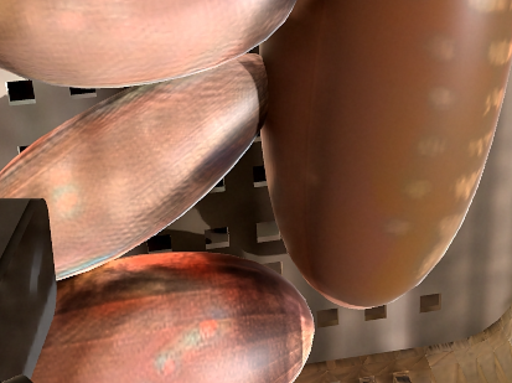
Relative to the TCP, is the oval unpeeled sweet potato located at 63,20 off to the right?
no
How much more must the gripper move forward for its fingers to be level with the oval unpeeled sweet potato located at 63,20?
Ignoring sideways offset, the oval unpeeled sweet potato located at 63,20 is ahead of the fingertips along the approach axis by 11.0 cm.
